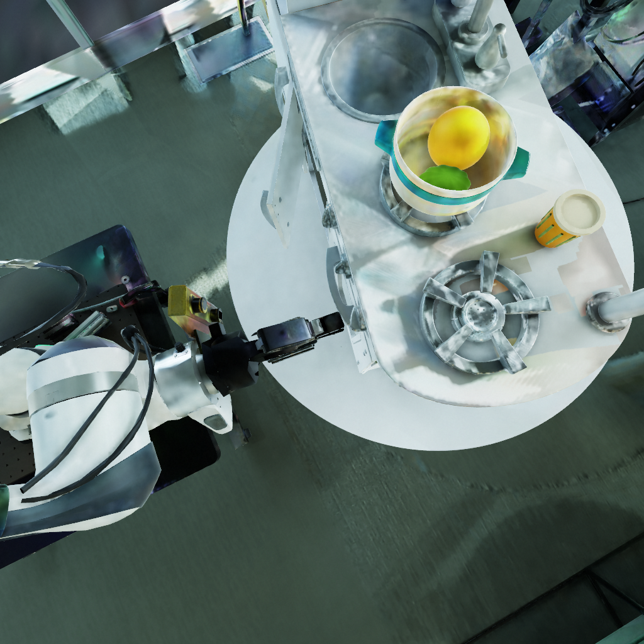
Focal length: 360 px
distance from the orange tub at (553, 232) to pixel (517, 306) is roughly 92 millimeters
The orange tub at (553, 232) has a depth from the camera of 401 millimeters.
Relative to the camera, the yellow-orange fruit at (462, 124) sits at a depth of 366 millimeters.
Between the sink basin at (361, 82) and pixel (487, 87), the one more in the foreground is pixel (487, 87).
